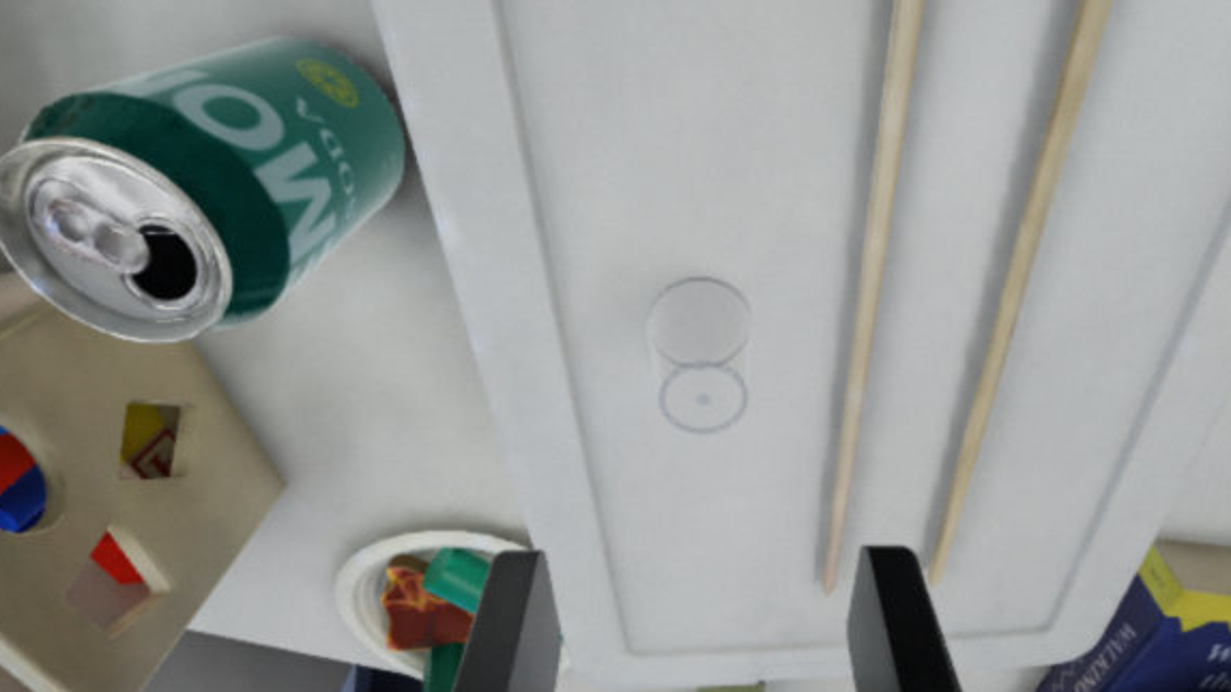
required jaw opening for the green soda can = 0.069 m
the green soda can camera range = 0.168 m
